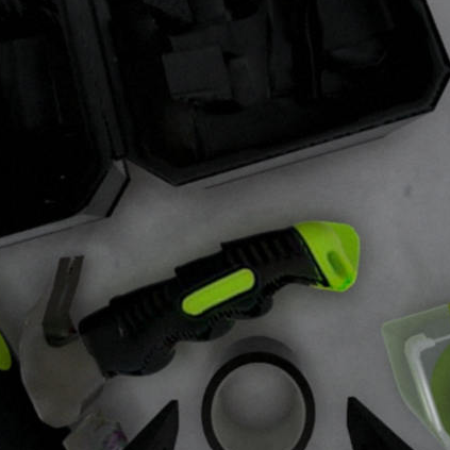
I need to center on the point at (30, 71). Shift left or right? Reply in plain English.
=> Left, that's it.
Relative to the gripper's current aim, how far over and up or down is the point at (203, 327)? Reply in plain English.
=> Roughly 2.6 centimeters left and 3.4 centimeters up.
Give me the depth of the point at (203, 327). Reply in plain English.
=> I'd say 10.9 centimeters.
How far forward along the gripper's pointing direction does the point at (30, 71) sit relative to the gripper's fingertips? Reply in plain English.
=> Around 2.7 centimeters to go.
In the gripper's frame, where vertically is the point at (30, 71) compared with the gripper's line of pointing? Reply in plain English.
=> 15.1 centimeters up in the wrist view.
